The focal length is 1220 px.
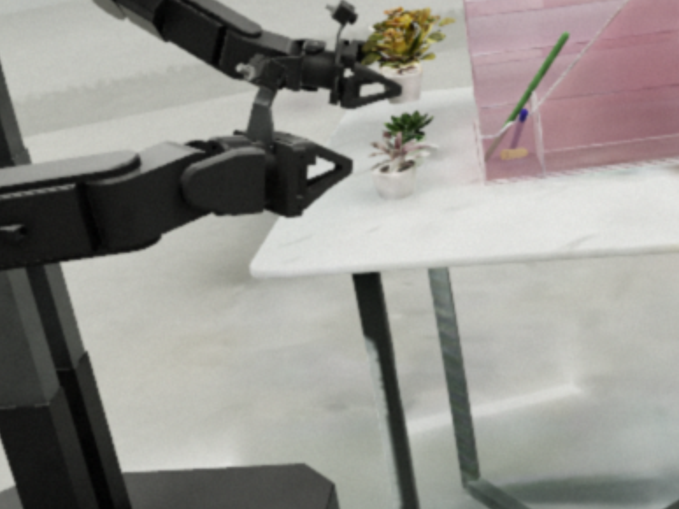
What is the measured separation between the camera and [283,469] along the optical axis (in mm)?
1992

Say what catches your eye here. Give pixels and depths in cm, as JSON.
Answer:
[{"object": "orange flower plant", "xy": [407, 71], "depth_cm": 178.1}]

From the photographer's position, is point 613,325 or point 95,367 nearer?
point 613,325

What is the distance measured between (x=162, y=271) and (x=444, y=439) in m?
1.329

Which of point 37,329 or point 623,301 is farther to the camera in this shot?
point 623,301

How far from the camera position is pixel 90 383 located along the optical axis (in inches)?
67.03

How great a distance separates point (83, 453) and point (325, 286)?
5.136 ft

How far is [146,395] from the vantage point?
283.9cm

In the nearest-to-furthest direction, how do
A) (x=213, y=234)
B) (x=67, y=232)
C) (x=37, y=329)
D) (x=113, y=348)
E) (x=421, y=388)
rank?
(x=67, y=232), (x=37, y=329), (x=421, y=388), (x=113, y=348), (x=213, y=234)

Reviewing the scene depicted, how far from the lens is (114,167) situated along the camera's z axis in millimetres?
1012

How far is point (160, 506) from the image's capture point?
195.3 cm

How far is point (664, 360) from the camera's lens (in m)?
2.594

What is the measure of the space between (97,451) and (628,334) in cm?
142.0

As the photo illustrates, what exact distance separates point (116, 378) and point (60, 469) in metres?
1.344

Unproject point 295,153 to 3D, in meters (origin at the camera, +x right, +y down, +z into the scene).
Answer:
(-0.038, -0.088, 1.076)

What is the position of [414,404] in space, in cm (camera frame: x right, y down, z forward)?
(16.1, 32.0, 260.0)

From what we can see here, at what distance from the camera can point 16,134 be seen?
156.6cm

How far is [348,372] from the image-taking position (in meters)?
2.778
